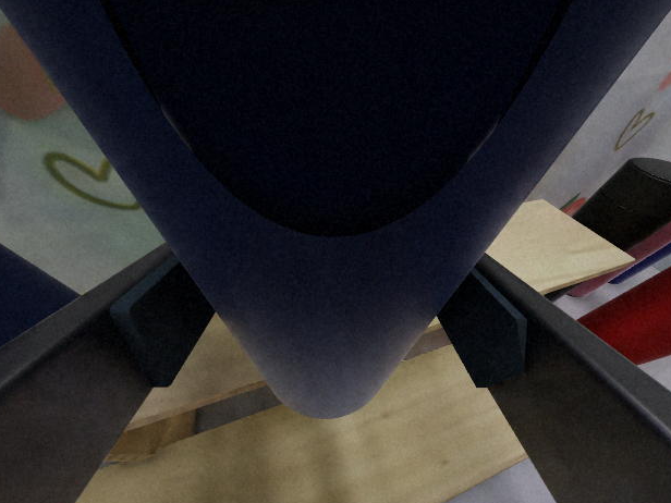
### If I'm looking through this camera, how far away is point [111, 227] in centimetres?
19.7cm

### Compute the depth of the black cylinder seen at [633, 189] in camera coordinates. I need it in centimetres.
22.2cm

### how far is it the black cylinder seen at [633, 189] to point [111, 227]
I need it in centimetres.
48.9cm

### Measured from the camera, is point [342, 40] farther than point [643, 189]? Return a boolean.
False

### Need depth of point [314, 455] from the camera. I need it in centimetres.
19.1cm

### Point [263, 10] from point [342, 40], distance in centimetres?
0.5cm

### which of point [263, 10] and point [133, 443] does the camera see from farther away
Point [133, 443]

